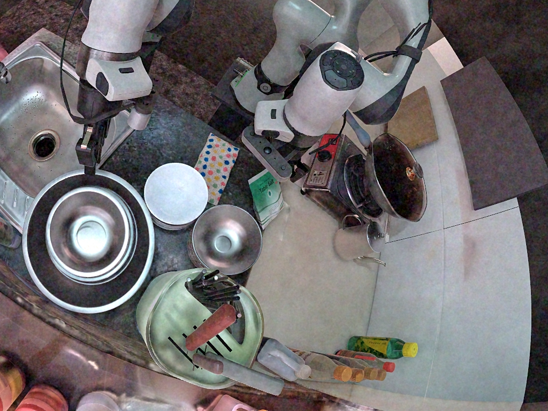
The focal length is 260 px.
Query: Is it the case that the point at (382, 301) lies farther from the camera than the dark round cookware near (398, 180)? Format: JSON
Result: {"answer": true}
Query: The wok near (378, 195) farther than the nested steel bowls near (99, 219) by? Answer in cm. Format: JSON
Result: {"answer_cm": 29.5}
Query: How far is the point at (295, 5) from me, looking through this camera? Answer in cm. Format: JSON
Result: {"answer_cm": 48.1}
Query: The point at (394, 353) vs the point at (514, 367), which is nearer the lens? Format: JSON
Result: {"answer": "point at (514, 367)"}
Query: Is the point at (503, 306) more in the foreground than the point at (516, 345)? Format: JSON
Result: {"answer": false}
